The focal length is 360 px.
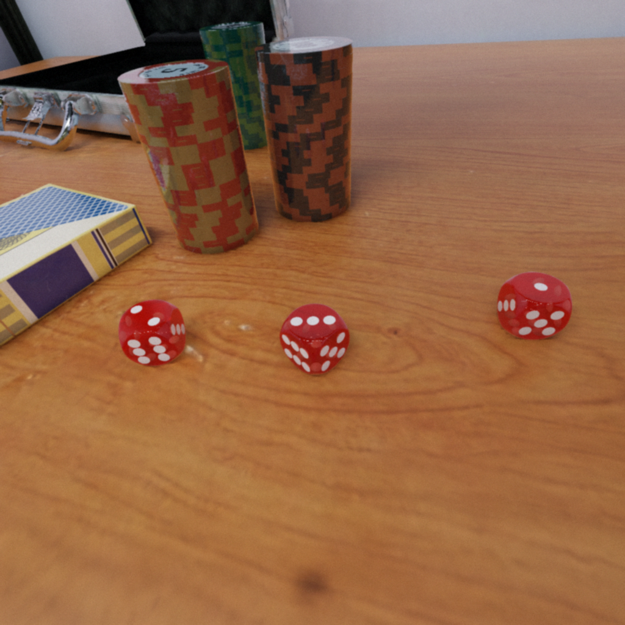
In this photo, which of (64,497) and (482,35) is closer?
(64,497)

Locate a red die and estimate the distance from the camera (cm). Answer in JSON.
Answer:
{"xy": [154, 321], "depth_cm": 11.2}

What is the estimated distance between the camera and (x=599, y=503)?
8.2 cm

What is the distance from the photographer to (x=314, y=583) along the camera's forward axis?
0.245ft

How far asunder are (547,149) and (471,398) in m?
0.200

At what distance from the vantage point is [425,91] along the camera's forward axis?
0.340 m

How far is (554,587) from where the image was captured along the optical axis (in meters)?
0.072

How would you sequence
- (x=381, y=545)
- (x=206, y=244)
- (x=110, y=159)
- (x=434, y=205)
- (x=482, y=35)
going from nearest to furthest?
1. (x=381, y=545)
2. (x=206, y=244)
3. (x=434, y=205)
4. (x=110, y=159)
5. (x=482, y=35)

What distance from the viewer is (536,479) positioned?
8.6 centimetres

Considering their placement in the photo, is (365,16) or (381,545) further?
(365,16)

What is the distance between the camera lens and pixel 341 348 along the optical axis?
0.111m

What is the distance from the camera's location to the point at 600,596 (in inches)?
2.76

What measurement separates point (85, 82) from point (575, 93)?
1.490 ft

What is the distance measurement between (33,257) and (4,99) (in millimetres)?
284

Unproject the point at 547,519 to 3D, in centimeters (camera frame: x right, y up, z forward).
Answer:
(5.2, -4.6, 8.0)

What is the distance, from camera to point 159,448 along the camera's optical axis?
0.323 feet

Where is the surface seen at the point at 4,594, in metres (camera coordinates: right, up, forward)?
(-0.065, -0.060, 0.077)

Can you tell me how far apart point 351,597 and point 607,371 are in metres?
0.094
